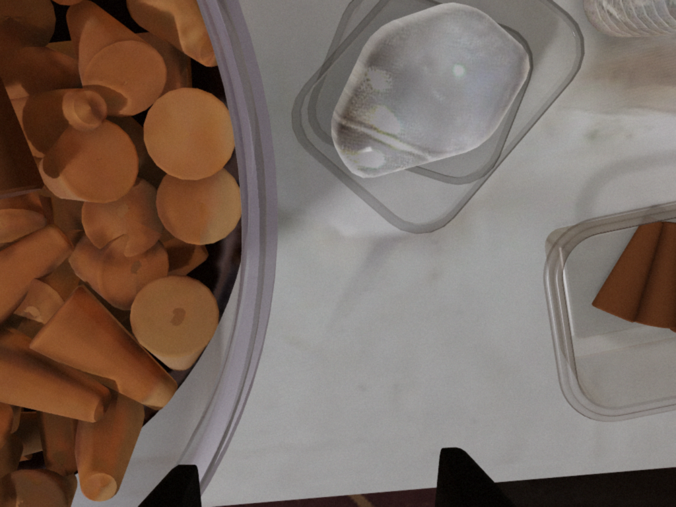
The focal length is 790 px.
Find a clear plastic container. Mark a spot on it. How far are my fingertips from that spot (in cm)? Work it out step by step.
Where the fingertips would meet: at (318, 488), depth ≈ 11.2 cm
Clear plastic container: at (495, 72), depth ≈ 25.3 cm
Forward = object depth − fingertip depth = 25.3 − 11.2 = 14.1 cm
Right of the fingertips ≈ 5.4 cm
Down from the fingertips ≈ -9.2 cm
Straight-line distance = √(forward² + right² + down²) = √(14.1² + 5.4² + (-9.2)²) = 17.7 cm
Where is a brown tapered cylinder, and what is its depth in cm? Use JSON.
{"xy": [618, 284], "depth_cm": 29.8}
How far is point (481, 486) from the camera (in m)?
0.09
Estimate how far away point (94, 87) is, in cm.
15.6
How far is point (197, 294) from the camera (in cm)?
15.7
